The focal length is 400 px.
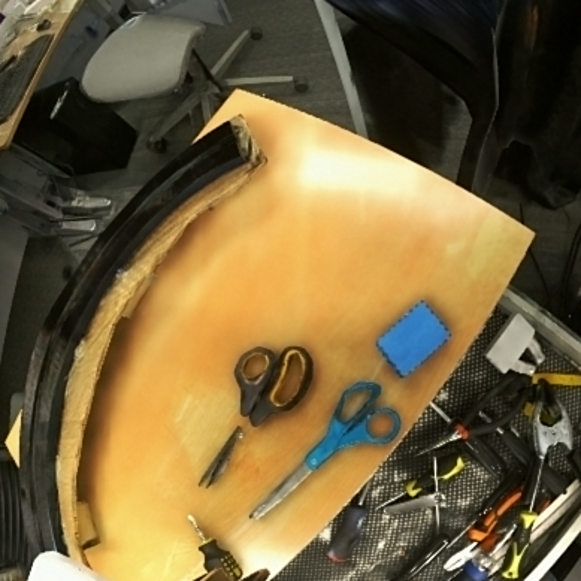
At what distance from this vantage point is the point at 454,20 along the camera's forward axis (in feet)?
2.012

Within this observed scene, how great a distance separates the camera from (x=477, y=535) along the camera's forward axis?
0.409 meters

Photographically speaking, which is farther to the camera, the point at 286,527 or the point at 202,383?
the point at 202,383

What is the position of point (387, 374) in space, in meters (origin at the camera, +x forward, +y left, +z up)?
(0.399, -0.100, -0.084)

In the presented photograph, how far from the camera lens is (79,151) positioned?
166.3 cm

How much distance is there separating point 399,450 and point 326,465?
5.52 inches

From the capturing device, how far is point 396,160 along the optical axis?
0.452 metres

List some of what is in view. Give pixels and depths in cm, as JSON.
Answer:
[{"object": "open drawer", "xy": [551, 336], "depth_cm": 43.6}, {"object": "black curved track", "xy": [50, 448], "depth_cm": 41.9}, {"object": "black handled scissors", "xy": [248, 392], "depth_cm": 42.7}]

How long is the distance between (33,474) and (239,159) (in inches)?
19.11

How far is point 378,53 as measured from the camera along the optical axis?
1.545 m

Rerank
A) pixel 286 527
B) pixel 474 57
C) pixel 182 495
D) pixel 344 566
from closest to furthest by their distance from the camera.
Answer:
1. pixel 286 527
2. pixel 182 495
3. pixel 344 566
4. pixel 474 57

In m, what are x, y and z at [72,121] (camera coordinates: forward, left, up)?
(1.457, 0.916, 0.746)

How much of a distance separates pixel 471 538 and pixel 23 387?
6.809ft

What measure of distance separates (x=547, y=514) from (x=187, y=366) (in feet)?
1.640

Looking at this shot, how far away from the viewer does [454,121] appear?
53.89 inches

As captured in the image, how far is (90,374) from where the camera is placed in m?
0.443

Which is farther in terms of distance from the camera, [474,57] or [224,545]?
[474,57]

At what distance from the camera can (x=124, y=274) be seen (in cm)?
46.1
